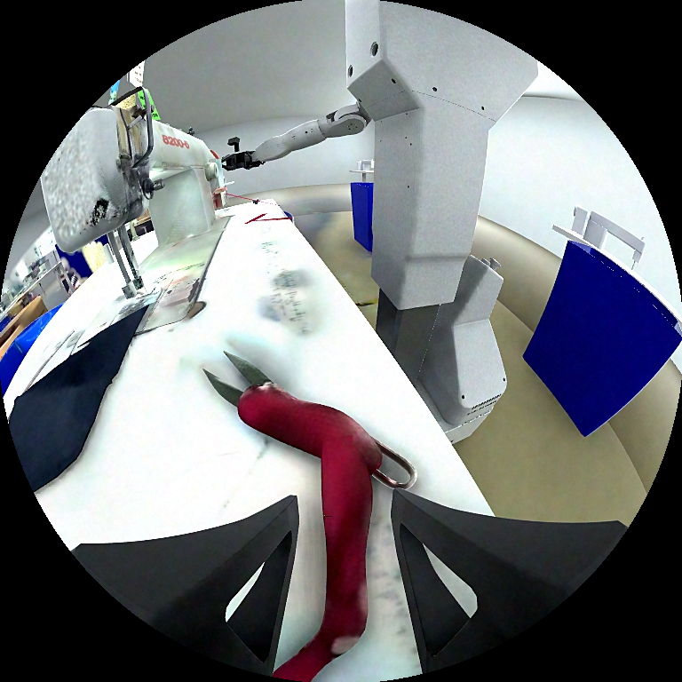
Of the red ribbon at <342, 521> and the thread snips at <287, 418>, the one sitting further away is the thread snips.
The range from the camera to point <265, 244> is 33 centimeters.
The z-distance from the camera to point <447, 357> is 63 centimeters.
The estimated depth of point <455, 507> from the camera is 8 centimeters.
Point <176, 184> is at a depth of 34 centimeters.
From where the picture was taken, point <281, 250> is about 31 centimeters away.
